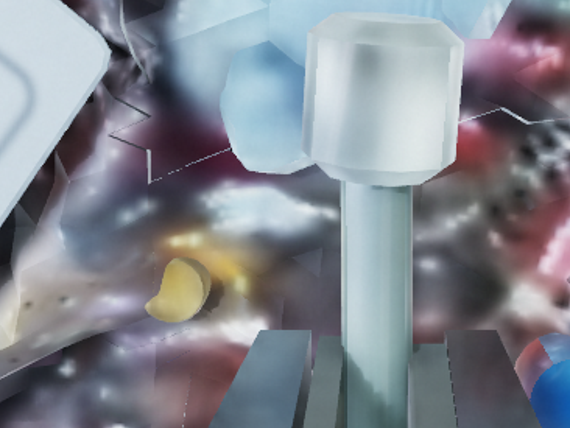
Query: I need the actual distance from pixel (x=349, y=139) to pixel (x=449, y=294), not the on-screen one. Use millimetres. Format: JSON
Result: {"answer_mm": 56}
Query: I need the actual distance from pixel (x=552, y=69) to pixel (x=312, y=416), not the on-screen one. Use millimetres. Format: JSON
Result: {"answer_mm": 53}
Query: I need the actual distance from pixel (x=170, y=184) to pixel (x=506, y=232), not the on-screen one. Use millimetres. Format: JSON
Result: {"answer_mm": 35}
Query: Say the depth of pixel (x=506, y=232). Use millimetres. Format: JSON
Result: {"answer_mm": 127}
